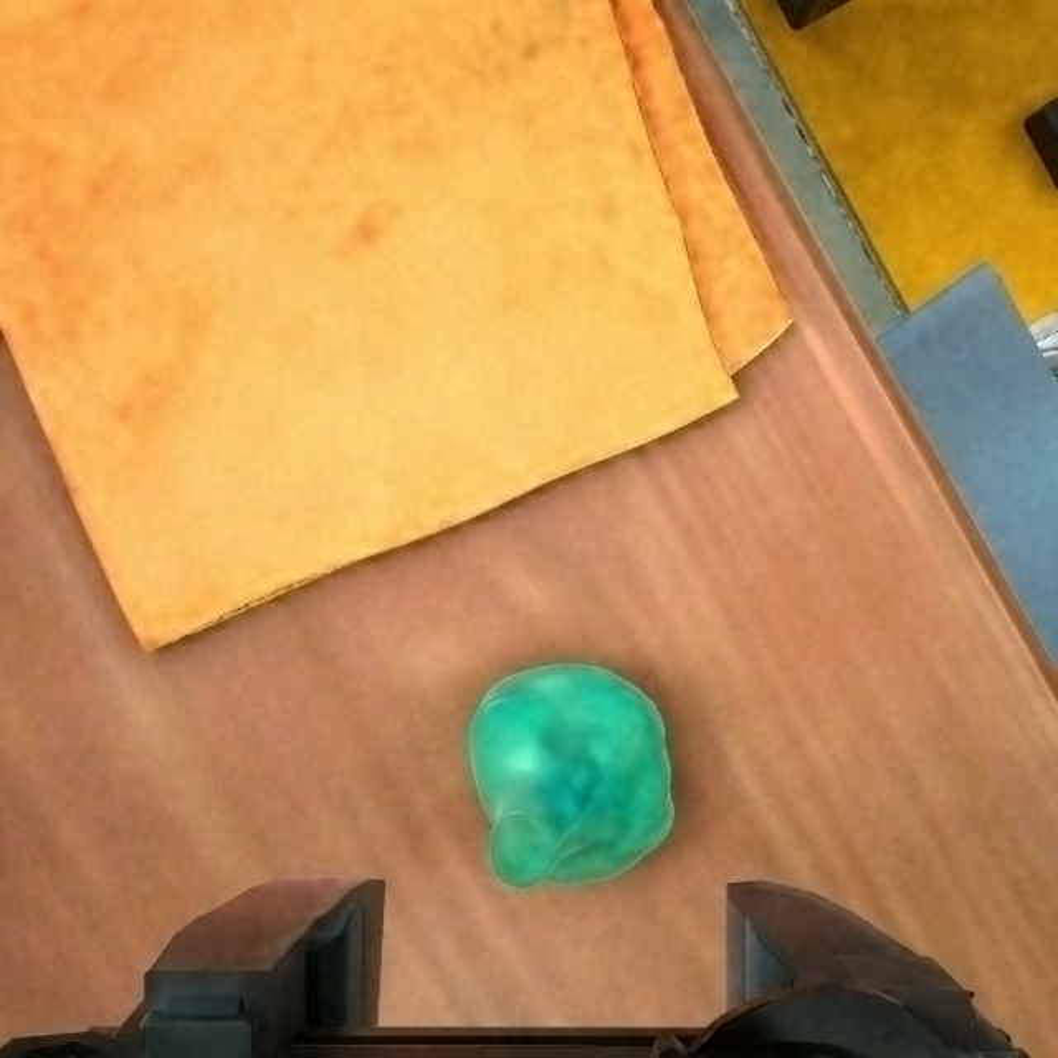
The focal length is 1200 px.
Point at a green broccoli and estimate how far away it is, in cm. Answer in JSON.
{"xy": [597, 754], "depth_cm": 24.8}
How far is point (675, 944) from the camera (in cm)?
28.3
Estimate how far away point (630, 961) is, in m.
0.284
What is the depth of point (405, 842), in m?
0.282
